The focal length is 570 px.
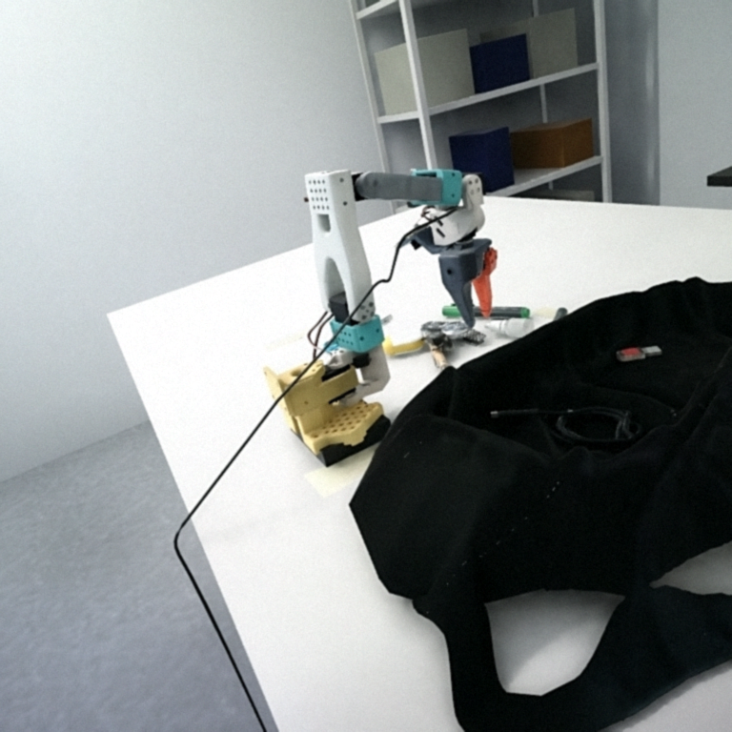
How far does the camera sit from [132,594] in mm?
1567

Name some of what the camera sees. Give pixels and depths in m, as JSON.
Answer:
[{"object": "black coiled cord", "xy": [621, 417], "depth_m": 0.486}]

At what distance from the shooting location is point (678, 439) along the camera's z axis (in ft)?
1.288

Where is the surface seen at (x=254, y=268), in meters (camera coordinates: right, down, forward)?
(-0.269, -0.237, 1.389)

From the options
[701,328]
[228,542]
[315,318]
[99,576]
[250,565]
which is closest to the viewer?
[250,565]

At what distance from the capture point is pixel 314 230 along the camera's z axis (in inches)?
22.24

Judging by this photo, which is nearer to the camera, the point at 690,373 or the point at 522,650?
the point at 522,650

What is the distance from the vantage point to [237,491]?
56.2 centimetres

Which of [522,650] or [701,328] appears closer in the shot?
[522,650]

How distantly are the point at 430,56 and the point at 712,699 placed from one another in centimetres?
245.3

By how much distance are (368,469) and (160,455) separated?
1.935 metres

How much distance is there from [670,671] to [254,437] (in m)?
0.457

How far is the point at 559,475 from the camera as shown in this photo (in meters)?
0.379

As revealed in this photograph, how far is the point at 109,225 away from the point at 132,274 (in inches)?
8.11

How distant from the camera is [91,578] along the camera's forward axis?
1666mm

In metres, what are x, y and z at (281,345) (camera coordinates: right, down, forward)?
(-0.131, -0.032, 0.888)

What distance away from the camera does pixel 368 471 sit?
48.2 cm

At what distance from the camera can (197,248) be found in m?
2.430
